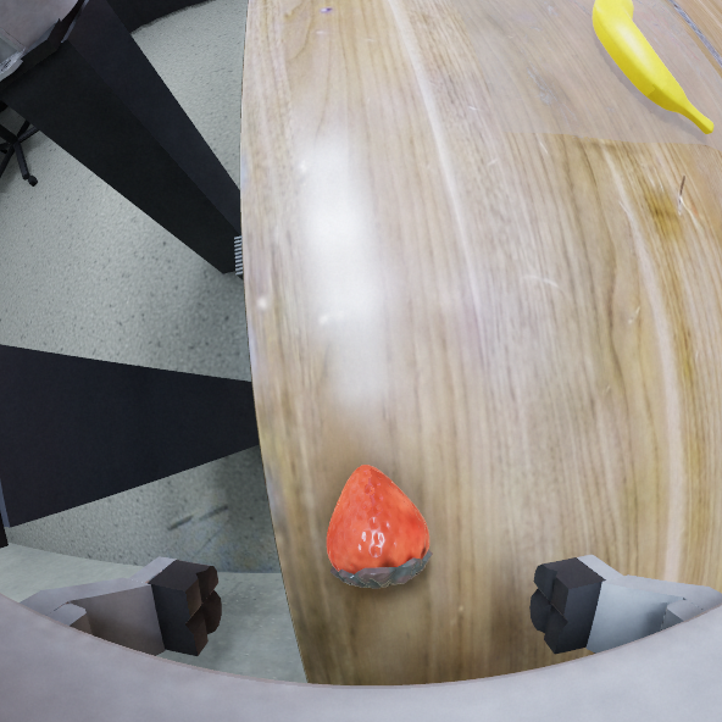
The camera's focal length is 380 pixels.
**Question:** I want to know how far point (x=401, y=220) is from the camera.
**Answer:** 17.9 centimeters.

**Question:** Calculate the distance from point (x=594, y=548) to the yellow banana at (x=611, y=35).
**Answer:** 33.3 centimeters.

**Question:** Please tell me the depth of the yellow banana at (x=611, y=35) as seen from the camera.
**Answer:** 16.0 centimeters.

**Question:** What's the distance to point (x=360, y=271) from the camera position?
**Answer:** 17.8 centimeters.

**Question:** Which lies at the greater depth: point (x=103, y=27) or point (x=340, y=538)?
**Answer:** Point (x=103, y=27).

**Question:** Distance from camera: which is greater, point (x=212, y=289) or point (x=594, y=548)?
**Answer:** Point (x=212, y=289).

**Question:** If I'm looking through this camera, how far away is point (x=309, y=614)?
**Answer:** 16.3 centimeters.

**Question:** What is the direct line distance between point (x=309, y=614) and point (x=212, y=289)?
**Answer:** 108.3 centimeters.

